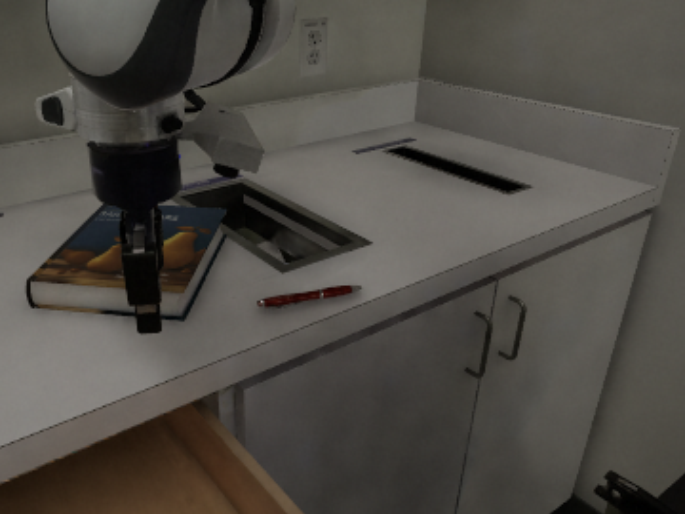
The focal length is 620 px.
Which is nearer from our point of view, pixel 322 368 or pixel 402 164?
pixel 322 368

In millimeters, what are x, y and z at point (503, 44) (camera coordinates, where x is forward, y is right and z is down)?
(1368, 333, -452)

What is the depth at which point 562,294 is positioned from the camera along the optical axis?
1.102 m

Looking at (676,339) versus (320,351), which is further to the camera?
(676,339)

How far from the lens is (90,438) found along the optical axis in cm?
56.8

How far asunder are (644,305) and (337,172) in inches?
25.54

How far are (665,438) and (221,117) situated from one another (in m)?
1.202

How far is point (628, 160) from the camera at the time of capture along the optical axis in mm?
1214

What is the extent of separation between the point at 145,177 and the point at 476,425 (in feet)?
2.595

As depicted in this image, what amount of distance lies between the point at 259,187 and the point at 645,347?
0.826 m

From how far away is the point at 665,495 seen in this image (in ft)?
2.275

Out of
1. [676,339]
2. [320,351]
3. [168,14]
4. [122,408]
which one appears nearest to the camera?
[168,14]

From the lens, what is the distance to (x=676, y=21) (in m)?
1.122

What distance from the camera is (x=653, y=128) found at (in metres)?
1.167

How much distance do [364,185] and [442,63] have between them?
52.1 cm

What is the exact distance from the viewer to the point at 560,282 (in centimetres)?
108.2

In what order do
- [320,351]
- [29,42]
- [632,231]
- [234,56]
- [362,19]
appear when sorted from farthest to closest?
[362,19]
[632,231]
[29,42]
[320,351]
[234,56]

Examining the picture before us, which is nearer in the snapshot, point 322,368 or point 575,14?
point 322,368

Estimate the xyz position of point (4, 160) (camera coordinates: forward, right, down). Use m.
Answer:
(0.949, -0.558, -0.159)

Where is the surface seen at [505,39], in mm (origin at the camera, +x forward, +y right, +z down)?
(1361, 335, -462)

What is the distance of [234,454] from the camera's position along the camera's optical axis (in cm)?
62.6

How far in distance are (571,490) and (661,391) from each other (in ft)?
1.135

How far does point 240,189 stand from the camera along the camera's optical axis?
1128mm
